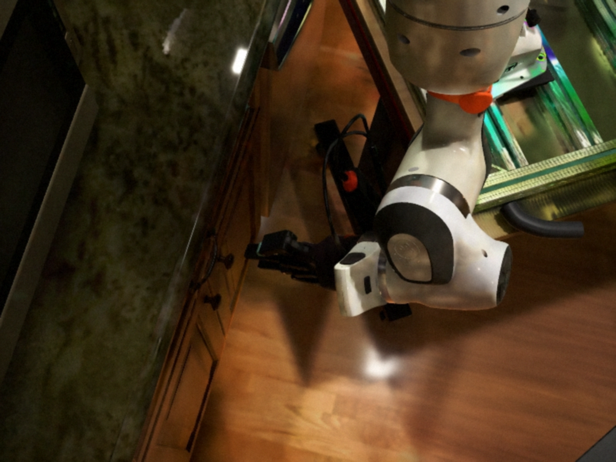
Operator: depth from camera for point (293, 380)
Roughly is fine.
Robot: Looks like 1.6 meters.
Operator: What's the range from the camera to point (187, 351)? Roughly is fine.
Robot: Point (187, 351) sits about 1.0 meters away.
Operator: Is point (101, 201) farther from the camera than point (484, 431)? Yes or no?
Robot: No
